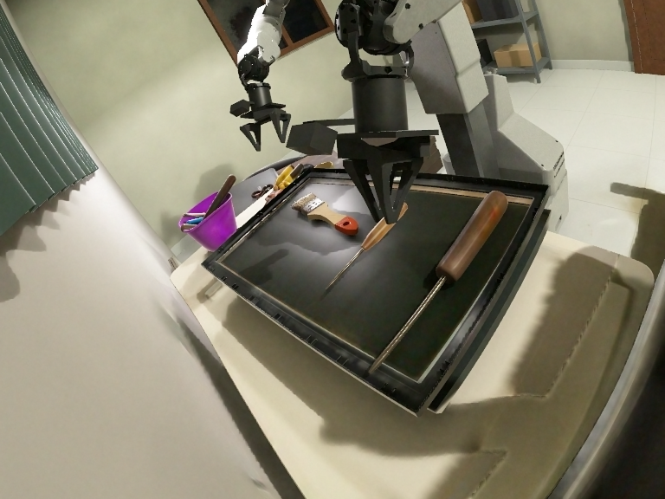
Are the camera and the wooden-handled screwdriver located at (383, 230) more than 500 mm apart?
nope
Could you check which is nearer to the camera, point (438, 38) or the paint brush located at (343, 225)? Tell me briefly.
Looks like the paint brush located at (343, 225).
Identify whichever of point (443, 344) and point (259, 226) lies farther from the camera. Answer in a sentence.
Point (259, 226) sits farther back.
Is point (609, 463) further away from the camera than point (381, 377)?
nope
